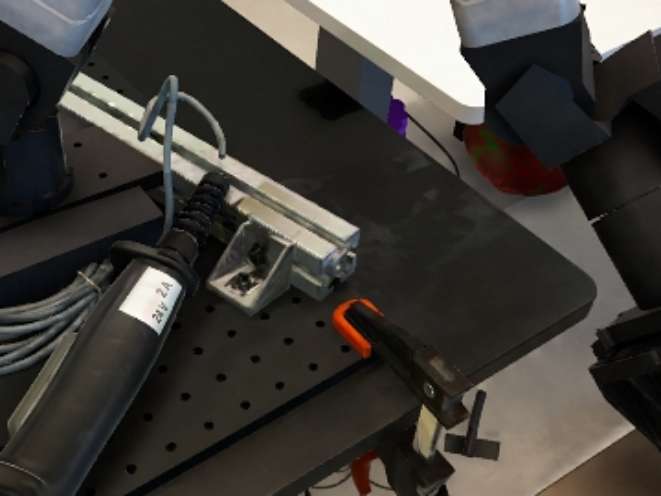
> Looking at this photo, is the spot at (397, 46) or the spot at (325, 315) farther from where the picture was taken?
The spot at (397, 46) lies farther out.
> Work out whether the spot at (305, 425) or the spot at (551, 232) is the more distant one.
The spot at (551, 232) is farther.
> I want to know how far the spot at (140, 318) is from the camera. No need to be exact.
Close to 50 centimeters.
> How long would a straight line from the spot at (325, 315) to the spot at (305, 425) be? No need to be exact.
Around 8 centimeters.
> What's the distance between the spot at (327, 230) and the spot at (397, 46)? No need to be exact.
Around 37 centimeters.
